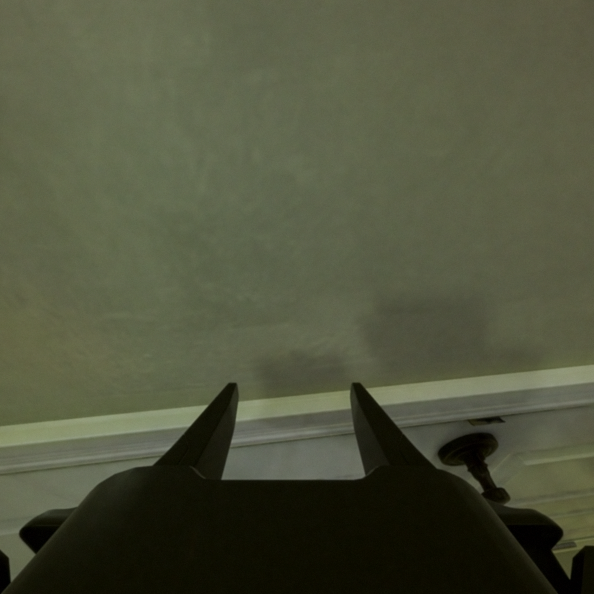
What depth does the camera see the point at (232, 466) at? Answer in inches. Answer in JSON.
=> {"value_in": 11.4}
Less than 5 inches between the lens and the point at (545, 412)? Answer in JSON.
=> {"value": false}
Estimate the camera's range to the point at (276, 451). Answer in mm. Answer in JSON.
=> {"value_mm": 279}
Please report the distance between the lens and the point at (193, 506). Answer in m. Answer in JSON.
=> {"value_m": 0.026}
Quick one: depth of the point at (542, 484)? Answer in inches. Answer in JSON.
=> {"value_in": 17.7}
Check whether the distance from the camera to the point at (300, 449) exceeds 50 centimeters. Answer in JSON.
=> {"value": false}
